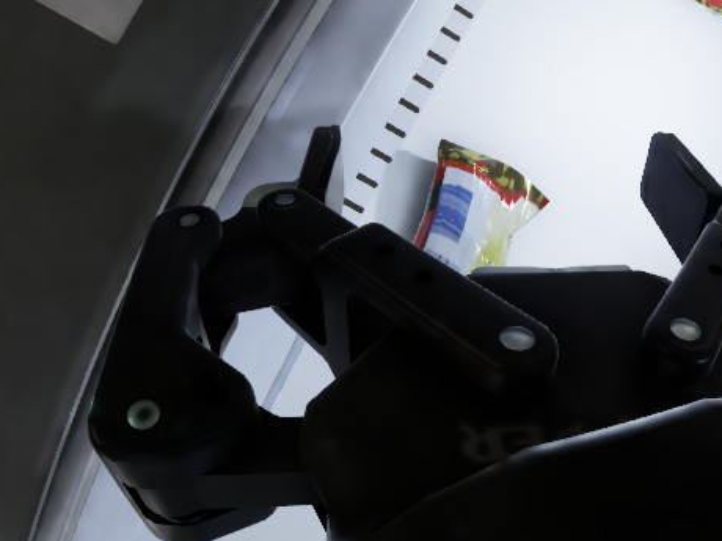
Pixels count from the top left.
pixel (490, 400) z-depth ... 7.8 centimeters
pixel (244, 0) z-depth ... 16.3 centimeters
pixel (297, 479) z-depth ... 7.8 centimeters
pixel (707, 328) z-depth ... 7.6 centimeters
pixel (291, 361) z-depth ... 35.3 centimeters
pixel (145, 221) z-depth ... 17.4 centimeters
